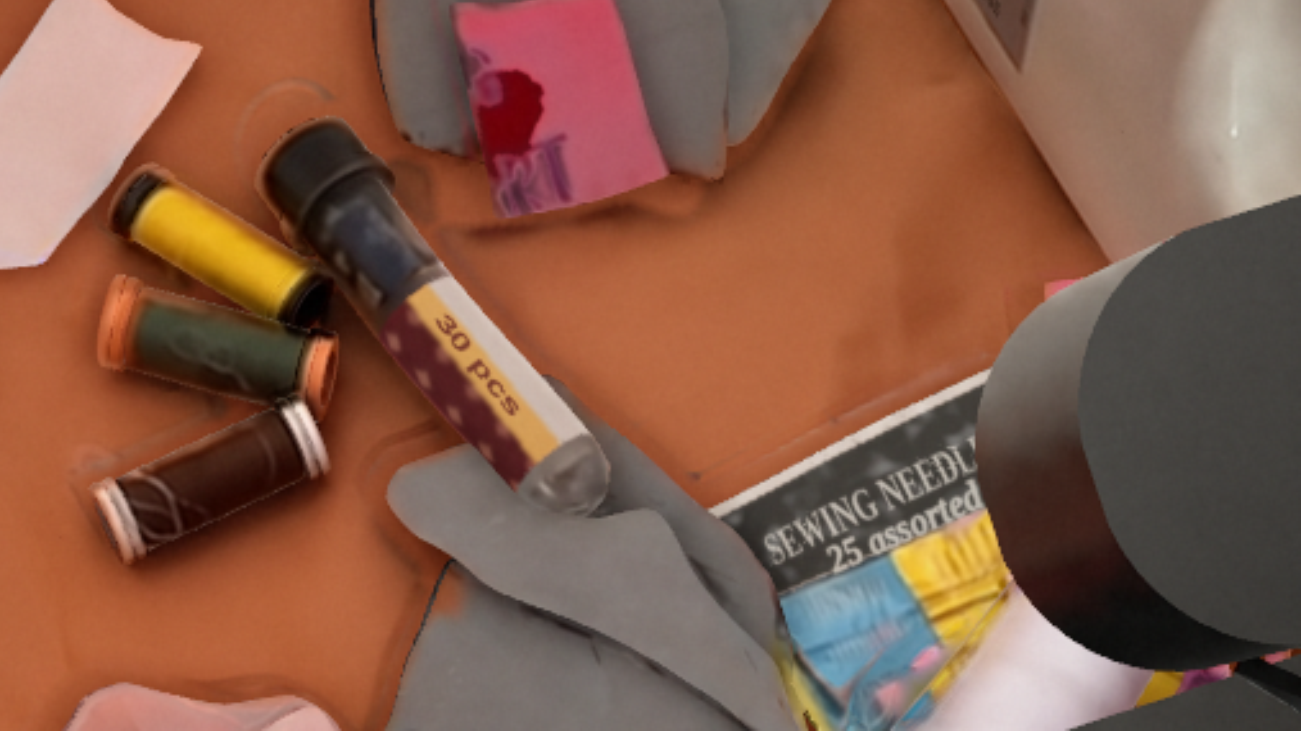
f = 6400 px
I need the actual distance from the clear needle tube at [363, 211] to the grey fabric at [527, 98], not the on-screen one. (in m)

About 0.06 m.

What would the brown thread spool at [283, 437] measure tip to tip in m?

About 0.06 m.

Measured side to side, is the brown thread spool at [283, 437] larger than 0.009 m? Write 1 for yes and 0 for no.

1

